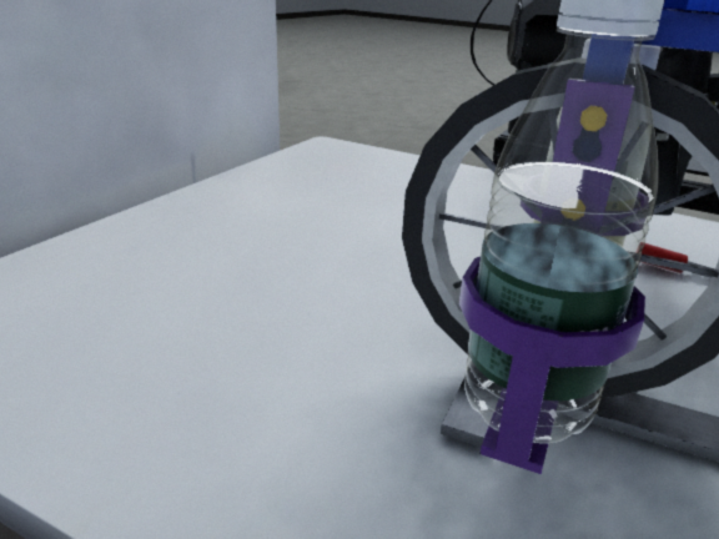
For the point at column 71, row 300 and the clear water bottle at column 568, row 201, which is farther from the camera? the point at column 71, row 300
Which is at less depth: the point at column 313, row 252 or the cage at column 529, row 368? the cage at column 529, row 368
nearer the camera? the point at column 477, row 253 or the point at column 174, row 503 the point at column 174, row 503
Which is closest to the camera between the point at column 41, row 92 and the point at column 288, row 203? the point at column 41, row 92
